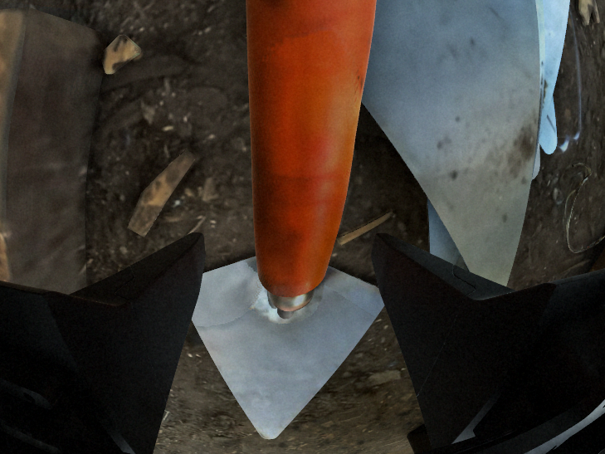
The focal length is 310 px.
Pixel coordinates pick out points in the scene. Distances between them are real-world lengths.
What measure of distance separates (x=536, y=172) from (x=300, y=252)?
0.477 feet

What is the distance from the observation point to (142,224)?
5.85 inches

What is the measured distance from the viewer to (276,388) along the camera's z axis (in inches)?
8.46

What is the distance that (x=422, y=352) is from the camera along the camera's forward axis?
7.8cm

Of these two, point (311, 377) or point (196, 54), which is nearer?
point (196, 54)

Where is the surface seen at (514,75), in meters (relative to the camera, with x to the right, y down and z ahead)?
(0.090, -0.059, 0.099)

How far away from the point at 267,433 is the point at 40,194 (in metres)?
0.26

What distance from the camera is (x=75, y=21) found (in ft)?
0.36

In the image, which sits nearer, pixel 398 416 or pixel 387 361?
pixel 387 361

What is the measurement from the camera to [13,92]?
65 mm

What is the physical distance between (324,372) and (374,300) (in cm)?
6.8

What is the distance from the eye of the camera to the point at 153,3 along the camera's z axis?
4.40 inches

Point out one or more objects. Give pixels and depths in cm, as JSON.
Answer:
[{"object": "short wood offcut", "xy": [158, 198], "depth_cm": 14.4}, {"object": "chunky wood chip", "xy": [122, 55], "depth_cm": 11.5}]

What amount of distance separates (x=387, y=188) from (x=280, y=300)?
84mm

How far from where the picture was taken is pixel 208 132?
140mm

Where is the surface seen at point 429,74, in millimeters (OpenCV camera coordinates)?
(47, -53, 98)

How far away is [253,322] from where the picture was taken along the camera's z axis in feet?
0.62

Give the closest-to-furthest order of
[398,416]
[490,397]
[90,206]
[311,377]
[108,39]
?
[490,397], [108,39], [90,206], [311,377], [398,416]
